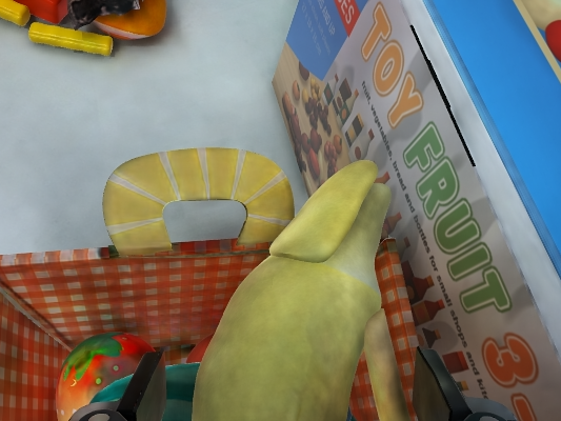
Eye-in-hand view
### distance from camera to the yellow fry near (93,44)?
It's 14.0 inches away.

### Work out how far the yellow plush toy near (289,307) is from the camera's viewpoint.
The depth is 6.9 inches.

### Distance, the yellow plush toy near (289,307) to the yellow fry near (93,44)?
approx 10.4 inches

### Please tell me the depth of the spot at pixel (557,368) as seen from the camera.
I'd say 6.7 inches.

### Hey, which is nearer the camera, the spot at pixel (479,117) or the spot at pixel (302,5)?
The spot at pixel (479,117), I think.

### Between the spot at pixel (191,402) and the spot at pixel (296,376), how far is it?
About 2.2 inches.

